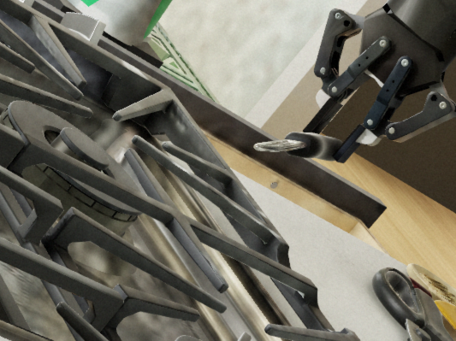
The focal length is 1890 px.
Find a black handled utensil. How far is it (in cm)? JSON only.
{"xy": [328, 145], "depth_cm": 156.1}
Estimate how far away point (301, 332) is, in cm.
114.3
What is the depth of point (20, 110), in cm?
125.9
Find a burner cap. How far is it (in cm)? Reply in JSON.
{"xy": [79, 140], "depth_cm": 125.9}
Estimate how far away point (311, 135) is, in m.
1.52
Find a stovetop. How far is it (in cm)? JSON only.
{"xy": [169, 123], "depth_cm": 142.4}
